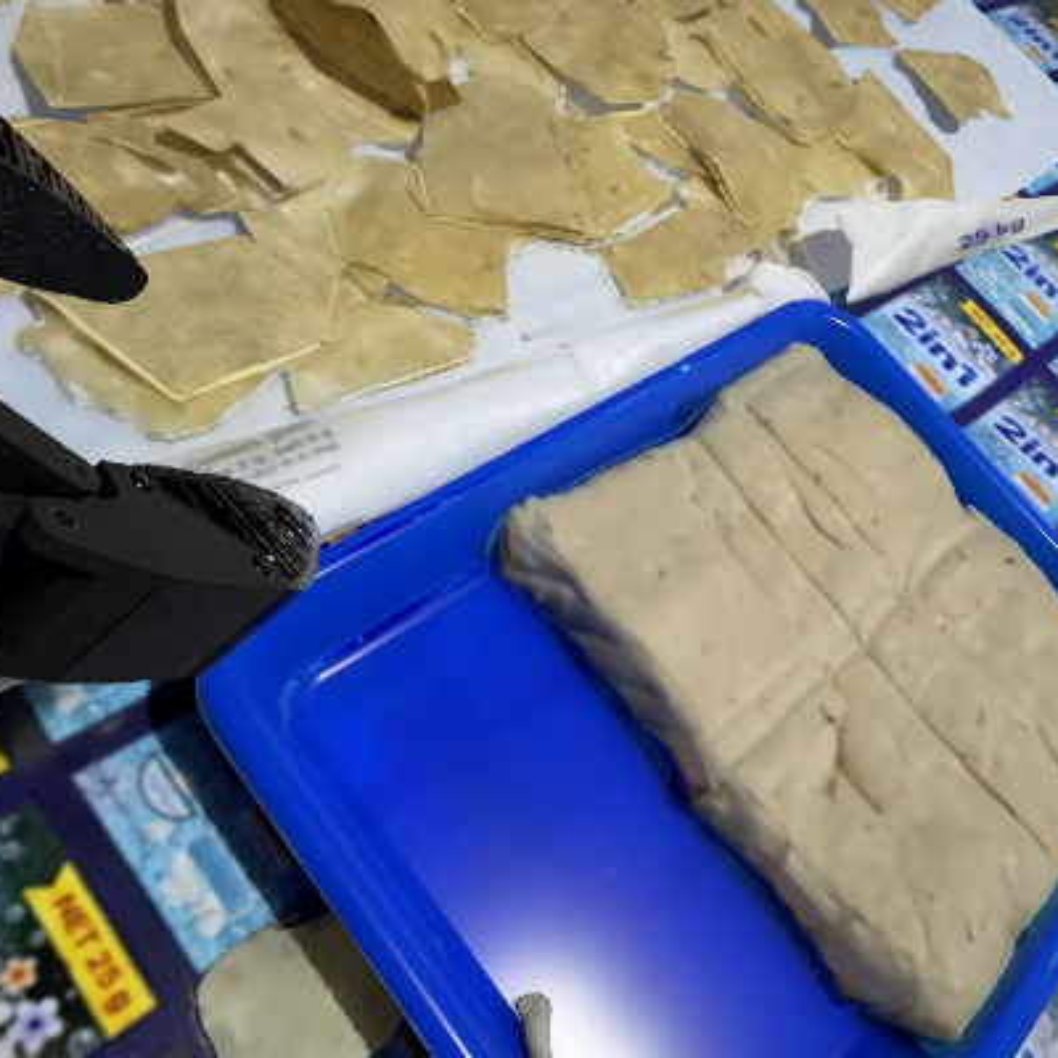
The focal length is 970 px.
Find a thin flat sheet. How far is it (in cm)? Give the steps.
Pixel: (778, 54)
Edge pixels: (727, 8), (838, 118)
Size in the image = sqrt((838 - 727)^2 + (118 - 8)^2) = 156 px
True size: about 9.6 cm
Distance from the camera = focal length * true size / size in the image = 970 * 9.6 / 156 = 59.7 cm
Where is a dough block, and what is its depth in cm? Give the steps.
Pixel: (858, 794)
Edge pixels: (669, 442), (1041, 904)
Size in the image = sqrt((1041 - 669)^2 + (904 - 442)^2) = 593 px
True size: about 21.0 cm
Distance from the camera = focal length * true size / size in the image = 970 * 21.0 / 593 = 34.4 cm
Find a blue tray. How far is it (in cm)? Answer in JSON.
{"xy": [554, 800], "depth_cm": 31.6}
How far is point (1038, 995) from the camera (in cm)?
30.7
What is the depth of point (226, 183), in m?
0.383
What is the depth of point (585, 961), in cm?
29.5
